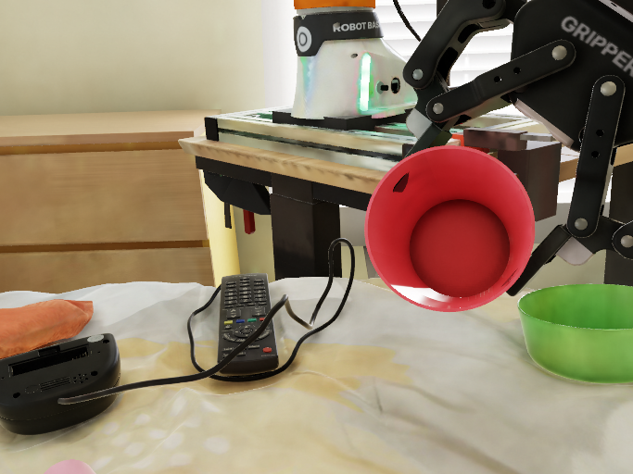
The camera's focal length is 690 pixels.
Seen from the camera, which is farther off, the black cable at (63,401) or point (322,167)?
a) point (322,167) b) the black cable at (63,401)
a
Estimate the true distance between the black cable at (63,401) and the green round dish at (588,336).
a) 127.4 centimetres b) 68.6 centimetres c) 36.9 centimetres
c
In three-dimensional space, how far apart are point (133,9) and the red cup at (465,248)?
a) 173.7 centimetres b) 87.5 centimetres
a
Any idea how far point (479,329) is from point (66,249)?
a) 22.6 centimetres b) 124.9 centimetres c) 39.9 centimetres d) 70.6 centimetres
b
